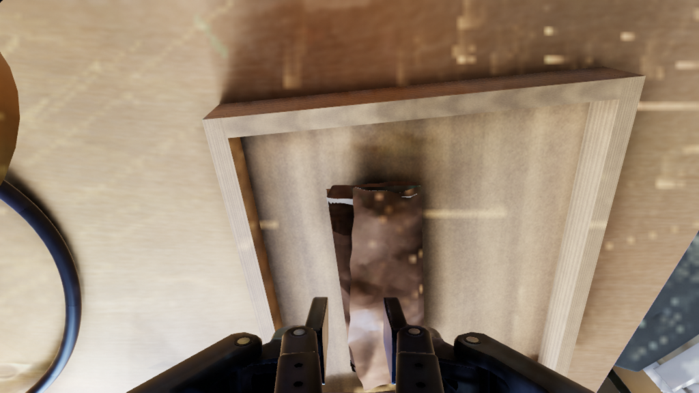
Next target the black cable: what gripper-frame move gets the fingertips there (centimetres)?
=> Left: 15.1 centimeters; up: 4.4 centimeters; forward: 0.6 centimeters.
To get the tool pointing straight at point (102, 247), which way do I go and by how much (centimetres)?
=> Left: 13.1 centimeters; up: 2.9 centimeters.
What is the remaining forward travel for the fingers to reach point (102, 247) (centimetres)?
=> Approx. 2.0 centimeters.
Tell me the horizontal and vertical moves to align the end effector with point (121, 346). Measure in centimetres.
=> Left: 14.0 centimeters; down: 3.8 centimeters.
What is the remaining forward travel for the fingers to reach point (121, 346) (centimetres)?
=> Approx. 4.7 centimeters.
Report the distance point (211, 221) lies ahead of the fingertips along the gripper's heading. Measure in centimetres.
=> Approx. 1.8 centimeters.
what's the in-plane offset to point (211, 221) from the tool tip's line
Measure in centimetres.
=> Left: 7.3 centimeters; up: 4.3 centimeters.
